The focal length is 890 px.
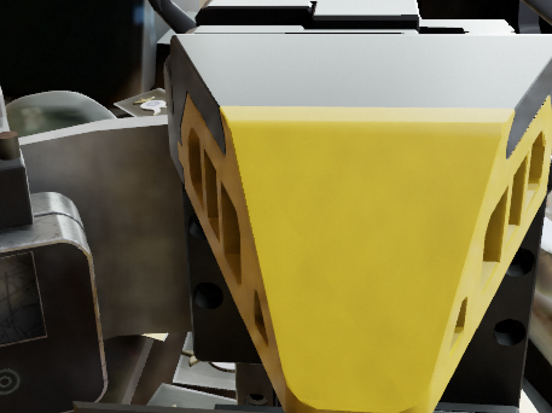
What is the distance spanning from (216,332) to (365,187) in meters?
0.09

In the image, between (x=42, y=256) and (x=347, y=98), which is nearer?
(x=347, y=98)

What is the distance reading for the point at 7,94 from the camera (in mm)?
706

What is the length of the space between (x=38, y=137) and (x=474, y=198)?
0.12m

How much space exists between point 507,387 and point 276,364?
0.323ft

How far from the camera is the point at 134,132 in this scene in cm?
18.8

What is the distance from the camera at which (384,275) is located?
3.89 inches

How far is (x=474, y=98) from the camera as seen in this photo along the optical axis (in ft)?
0.36

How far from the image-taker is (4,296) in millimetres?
182

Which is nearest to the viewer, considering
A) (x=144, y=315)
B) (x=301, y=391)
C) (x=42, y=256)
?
(x=301, y=391)

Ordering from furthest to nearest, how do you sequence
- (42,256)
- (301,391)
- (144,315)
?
(144,315), (42,256), (301,391)

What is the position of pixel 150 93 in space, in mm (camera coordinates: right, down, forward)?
(-98, -88, 694)

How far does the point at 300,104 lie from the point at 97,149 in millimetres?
89

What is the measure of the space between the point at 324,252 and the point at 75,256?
0.08 meters

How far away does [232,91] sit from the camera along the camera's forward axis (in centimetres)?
11.6

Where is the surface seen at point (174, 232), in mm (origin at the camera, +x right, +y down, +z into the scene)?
(-23, 6, 197)

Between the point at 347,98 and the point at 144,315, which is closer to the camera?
the point at 347,98

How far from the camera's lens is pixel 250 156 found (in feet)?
0.34

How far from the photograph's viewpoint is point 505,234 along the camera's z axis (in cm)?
11.7

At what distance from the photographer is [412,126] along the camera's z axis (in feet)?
0.34

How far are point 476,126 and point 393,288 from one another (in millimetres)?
22

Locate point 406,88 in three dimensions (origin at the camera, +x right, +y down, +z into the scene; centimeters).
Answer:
(1.7, -1.5, 11.5)
